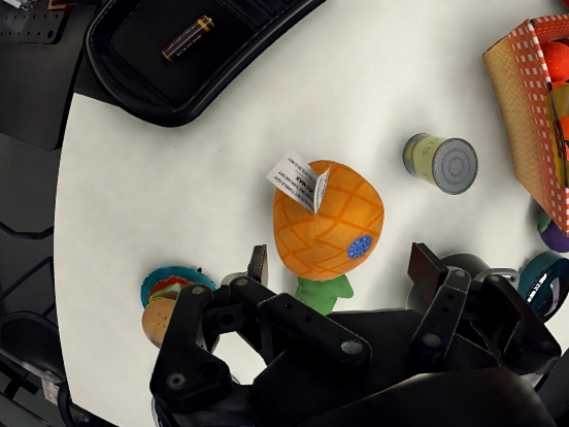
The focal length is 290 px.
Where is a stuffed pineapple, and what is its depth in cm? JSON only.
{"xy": [314, 228], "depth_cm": 17.6}
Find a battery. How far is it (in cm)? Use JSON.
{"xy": [175, 46], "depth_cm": 19.0}
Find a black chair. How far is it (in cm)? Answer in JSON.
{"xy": [14, 329], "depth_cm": 82.1}
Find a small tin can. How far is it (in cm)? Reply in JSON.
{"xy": [431, 155], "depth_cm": 18.2}
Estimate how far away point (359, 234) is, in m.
0.181
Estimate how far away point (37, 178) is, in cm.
102.6
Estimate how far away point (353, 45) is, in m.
0.198
